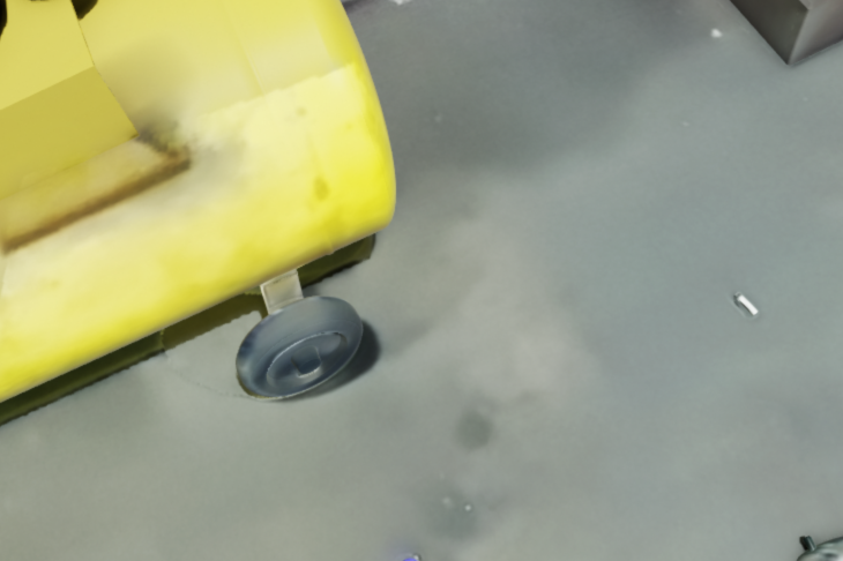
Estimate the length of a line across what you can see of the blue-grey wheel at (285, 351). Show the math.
Actual size ≈ 11.0 cm
Endpoints: (239, 375), (358, 316)
Apparent size = √((358 - 239)² + (375 - 316)²) = 133 px
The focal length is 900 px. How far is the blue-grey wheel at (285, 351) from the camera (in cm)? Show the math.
Depth = focal length · actual size / apparent size = 900 · 11.0 / 133 = 74.4 cm
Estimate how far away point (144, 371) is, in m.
0.850
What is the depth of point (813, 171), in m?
0.765
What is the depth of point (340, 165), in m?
0.585
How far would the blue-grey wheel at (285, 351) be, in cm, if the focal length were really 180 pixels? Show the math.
Depth = focal length · actual size / apparent size = 180 · 11.0 / 133 = 14.9 cm
